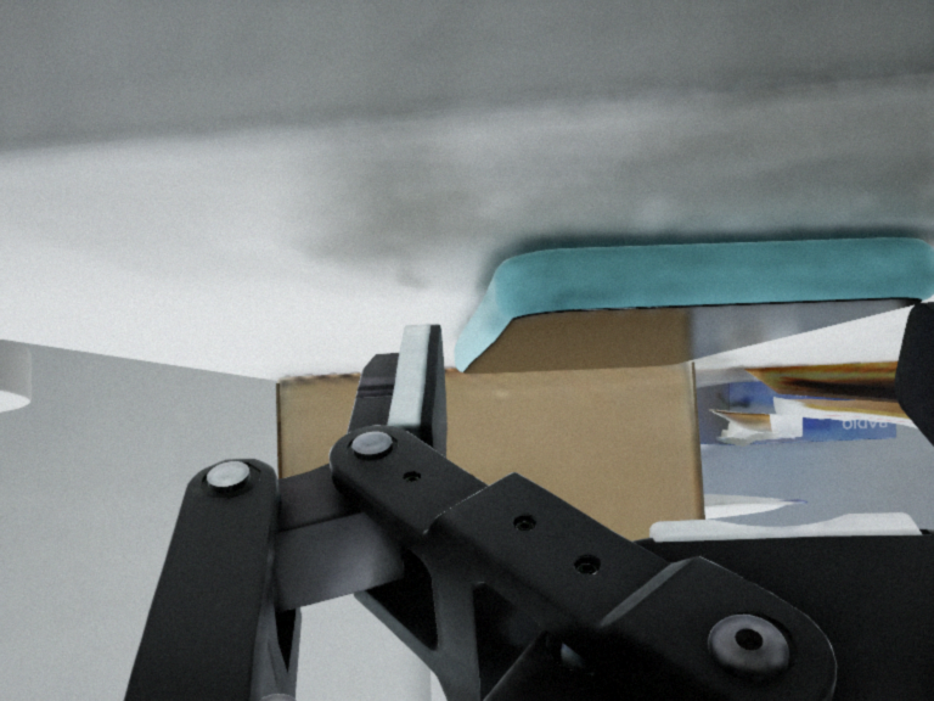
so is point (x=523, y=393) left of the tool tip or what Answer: yep
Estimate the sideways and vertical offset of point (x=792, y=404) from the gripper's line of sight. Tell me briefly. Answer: Roughly 13.8cm right and 16.2cm down.
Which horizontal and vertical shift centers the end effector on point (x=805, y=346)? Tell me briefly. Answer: 10.0cm right and 8.2cm down, then it's aligned.
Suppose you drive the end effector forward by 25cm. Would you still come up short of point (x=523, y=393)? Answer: nope
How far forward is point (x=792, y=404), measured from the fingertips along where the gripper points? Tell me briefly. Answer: 23.7cm or so.
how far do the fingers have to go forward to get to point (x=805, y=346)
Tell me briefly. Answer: Still 15.2cm.
